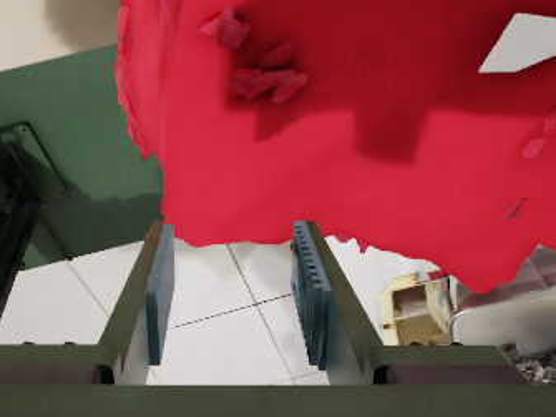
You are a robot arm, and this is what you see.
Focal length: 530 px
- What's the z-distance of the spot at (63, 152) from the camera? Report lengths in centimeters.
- Depth: 96.2 centimeters.
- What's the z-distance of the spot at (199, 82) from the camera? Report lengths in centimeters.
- Depth: 26.9 centimeters.
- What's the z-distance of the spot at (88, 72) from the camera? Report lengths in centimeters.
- Depth: 87.3 centimeters.
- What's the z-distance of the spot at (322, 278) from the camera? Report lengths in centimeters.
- Depth: 14.1 centimeters.
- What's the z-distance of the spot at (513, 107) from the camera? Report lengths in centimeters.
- Depth: 27.5 centimeters.
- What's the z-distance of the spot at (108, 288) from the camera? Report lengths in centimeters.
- Depth: 155.6 centimeters.
